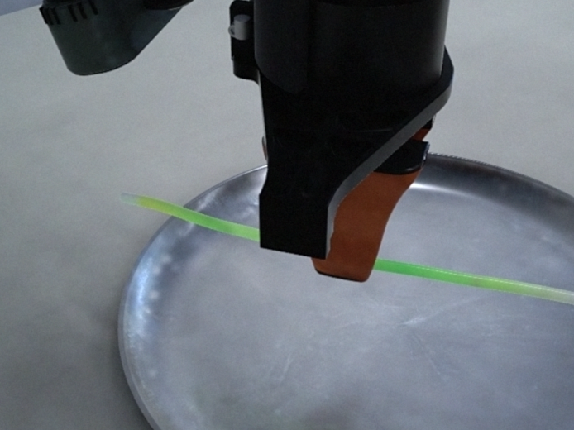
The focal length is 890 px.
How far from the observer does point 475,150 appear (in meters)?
0.54

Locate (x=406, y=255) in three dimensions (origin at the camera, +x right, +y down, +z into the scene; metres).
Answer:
(0.062, 0.021, 0.455)

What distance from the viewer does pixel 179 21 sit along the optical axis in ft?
2.25

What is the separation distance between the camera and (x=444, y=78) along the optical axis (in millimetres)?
297

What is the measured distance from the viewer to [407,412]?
37.0 centimetres

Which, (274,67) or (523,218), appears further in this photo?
(523,218)

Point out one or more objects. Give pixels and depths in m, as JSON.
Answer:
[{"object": "long thin green stalk", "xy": [467, 279], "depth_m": 0.350}]

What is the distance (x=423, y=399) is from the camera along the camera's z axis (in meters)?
0.38

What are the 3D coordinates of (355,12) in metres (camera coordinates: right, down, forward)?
(0.020, -0.060, 0.264)

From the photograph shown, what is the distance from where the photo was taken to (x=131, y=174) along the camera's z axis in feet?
1.69

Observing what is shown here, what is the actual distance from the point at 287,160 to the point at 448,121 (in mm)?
323

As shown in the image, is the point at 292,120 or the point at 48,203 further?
the point at 48,203

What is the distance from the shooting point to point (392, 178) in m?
0.30

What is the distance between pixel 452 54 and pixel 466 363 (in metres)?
0.32

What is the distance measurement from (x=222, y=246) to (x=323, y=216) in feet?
0.72

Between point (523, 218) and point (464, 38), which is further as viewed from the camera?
point (464, 38)

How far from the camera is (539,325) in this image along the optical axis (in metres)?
0.41

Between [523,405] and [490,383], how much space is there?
17 millimetres
